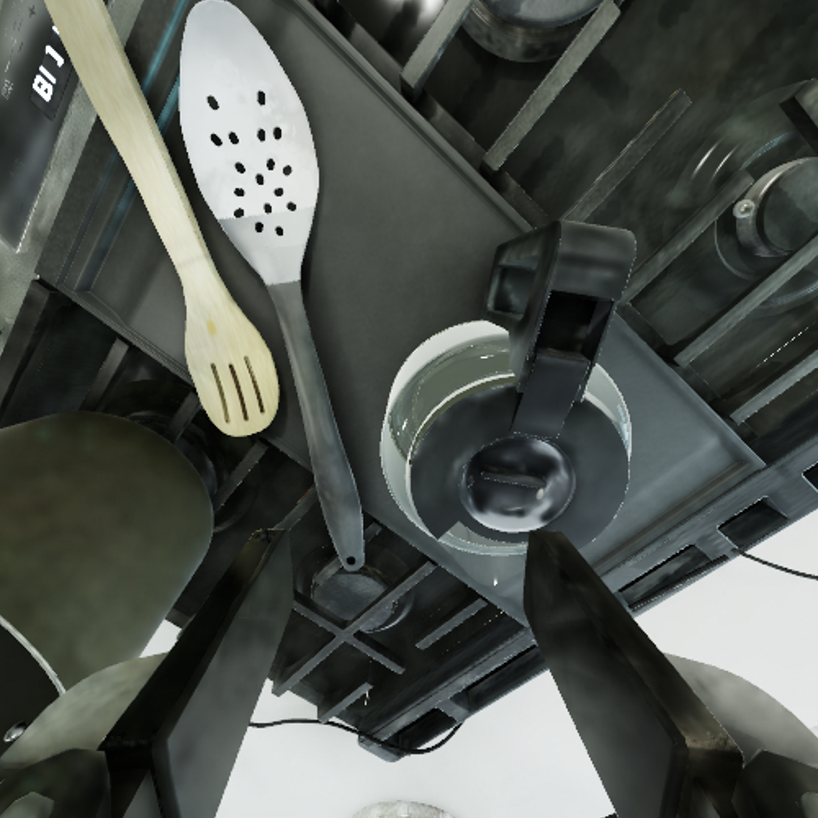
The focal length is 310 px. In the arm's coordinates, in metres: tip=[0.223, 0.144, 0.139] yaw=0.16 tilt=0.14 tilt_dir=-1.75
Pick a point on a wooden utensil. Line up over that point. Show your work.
Wooden utensil: pixel (102, 54)
Where the gripper would land: (408, 425)
Offset right in the image ≈ -0.162 m
Offset up in the image ≈ 0.176 m
Image right, in the arm's axes = (cos(yaw), sin(yaw)) = (cos(0.16), sin(0.16)) = (0.987, 0.159)
Image up, in the arm's axes = (-sin(yaw), cos(yaw)) = (-0.159, 0.987)
Move = offset right · image right + offset up · image up = -0.162 · (0.987, 0.159) + 0.176 · (-0.159, 0.987) = (-0.188, 0.148) m
Goal = tip + move = (0.223, 0.144) + (-0.188, 0.148) = (0.035, 0.292) m
Length of the move = √((-0.188)² + 0.148²) = 0.239 m
Lined up already (within 0.02 m)? 0.239 ≥ 0.02, so no
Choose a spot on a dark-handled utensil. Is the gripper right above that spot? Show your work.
Dark-handled utensil: pixel (211, 26)
Where the gripper would land: (408, 425)
Offset right in the image ≈ -0.100 m
Offset up in the image ≈ 0.183 m
Image right, in the arm's axes = (cos(yaw), sin(yaw)) = (cos(0.16), sin(0.16)) = (0.987, 0.159)
Image up, in the arm's axes = (-sin(yaw), cos(yaw)) = (-0.159, 0.987)
Move = offset right · image right + offset up · image up = -0.100 · (0.987, 0.159) + 0.183 · (-0.159, 0.987) = (-0.128, 0.165) m
Goal = tip + move = (0.223, 0.144) + (-0.128, 0.165) = (0.095, 0.309) m
Length of the move = √((-0.128)² + 0.165²) = 0.209 m
Lined up (within 0.02 m)? 0.209 ≥ 0.02, so no
